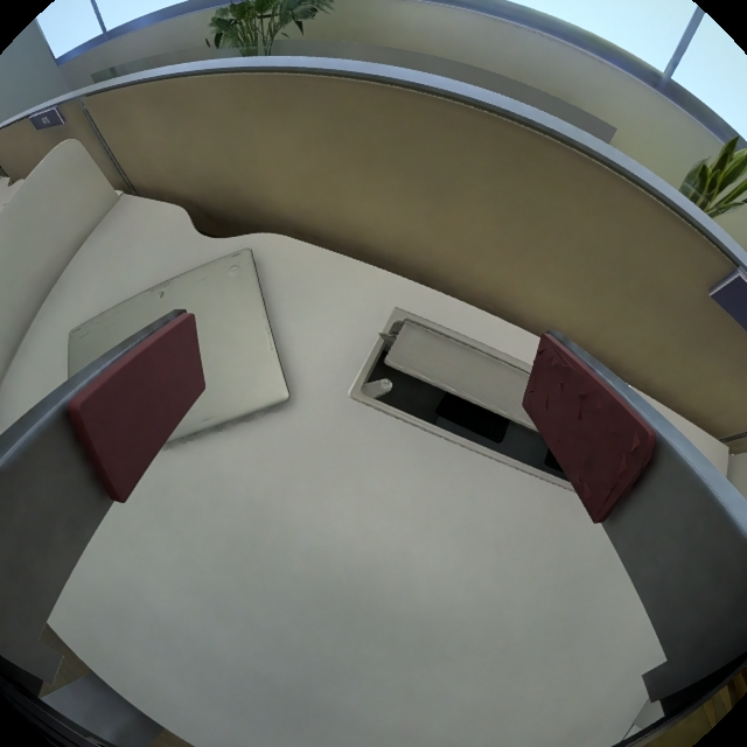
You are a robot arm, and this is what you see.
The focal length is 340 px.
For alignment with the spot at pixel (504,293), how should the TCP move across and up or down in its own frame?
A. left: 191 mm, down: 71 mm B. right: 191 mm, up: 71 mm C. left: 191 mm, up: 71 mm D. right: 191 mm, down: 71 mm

D

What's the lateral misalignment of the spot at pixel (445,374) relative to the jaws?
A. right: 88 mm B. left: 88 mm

A

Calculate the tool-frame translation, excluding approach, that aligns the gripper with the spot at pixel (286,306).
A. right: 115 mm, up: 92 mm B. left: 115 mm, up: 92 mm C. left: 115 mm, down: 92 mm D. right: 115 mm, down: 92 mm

C

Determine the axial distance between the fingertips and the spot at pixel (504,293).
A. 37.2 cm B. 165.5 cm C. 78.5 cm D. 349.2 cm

A

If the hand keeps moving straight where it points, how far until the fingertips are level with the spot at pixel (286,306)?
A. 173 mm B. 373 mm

B

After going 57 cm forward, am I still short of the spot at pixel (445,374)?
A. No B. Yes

A

